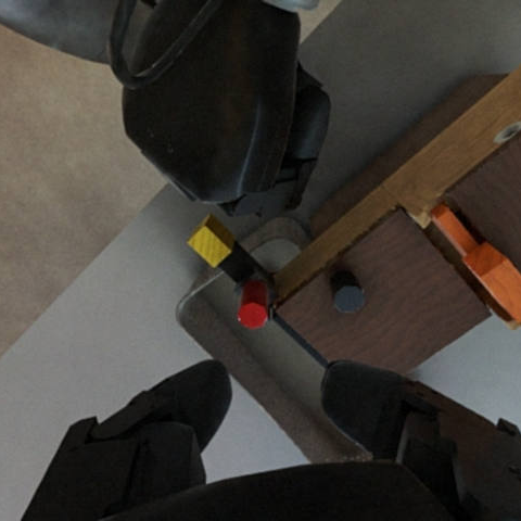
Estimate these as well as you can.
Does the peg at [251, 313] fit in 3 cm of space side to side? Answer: Yes.
